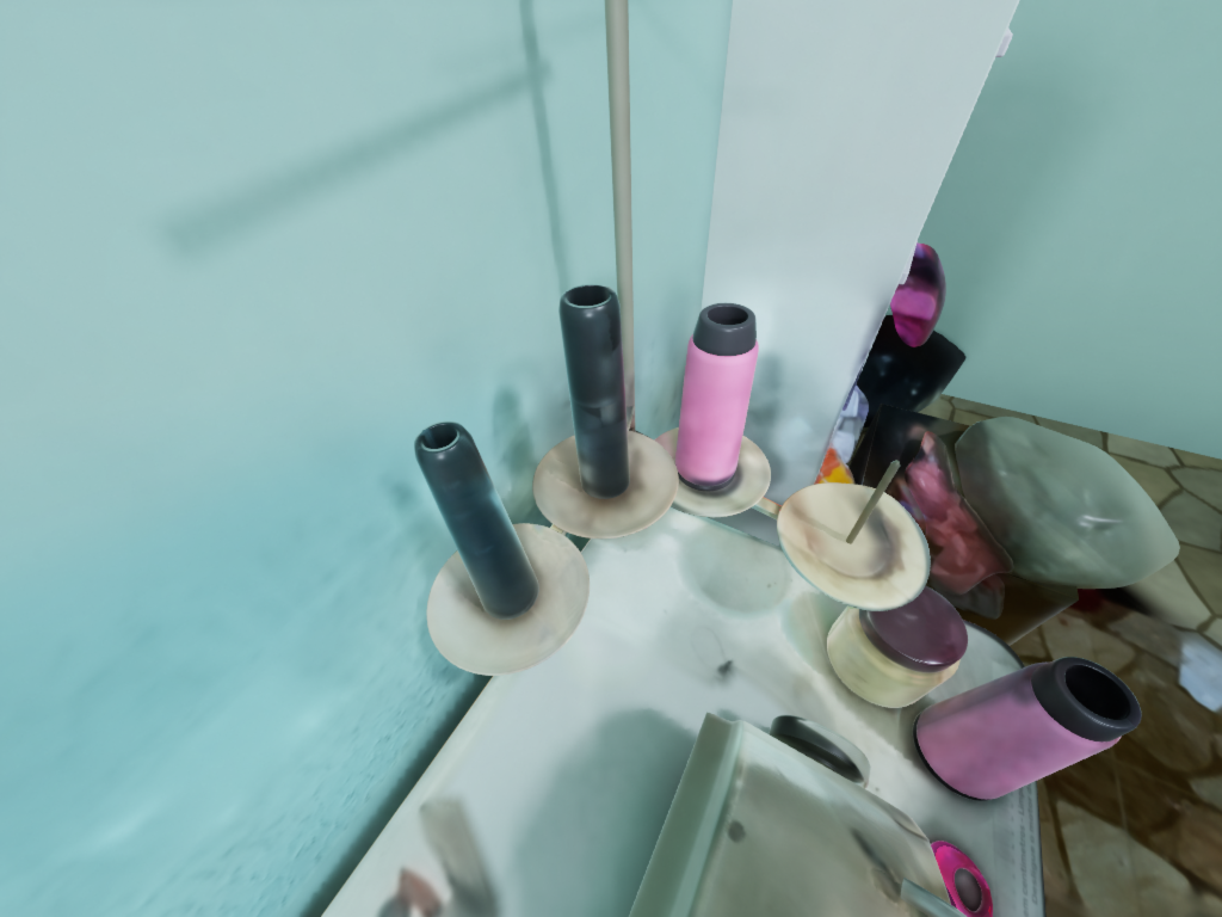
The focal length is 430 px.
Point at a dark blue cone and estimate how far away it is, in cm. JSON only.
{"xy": [488, 529], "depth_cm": 26.2}
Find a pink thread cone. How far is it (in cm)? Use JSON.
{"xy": [991, 727], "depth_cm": 32.1}
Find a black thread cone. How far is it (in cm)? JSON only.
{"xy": [609, 430], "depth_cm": 31.5}
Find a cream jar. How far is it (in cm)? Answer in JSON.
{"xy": [847, 628], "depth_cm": 41.1}
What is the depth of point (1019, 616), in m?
0.988
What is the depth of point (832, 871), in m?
0.203
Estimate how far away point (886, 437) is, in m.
1.240
